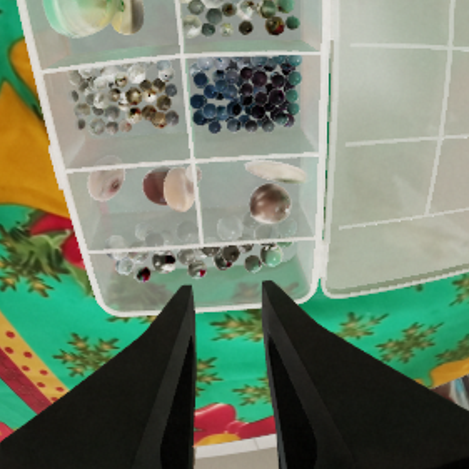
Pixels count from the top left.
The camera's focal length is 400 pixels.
- Not the length, the width: how wide is the glossy brown bead @ (x=269, y=207)?
- 1.6 cm wide.
- please estimate depth for the glossy brown bead @ (x=269, y=207)
- I'd estimate 14.9 cm.
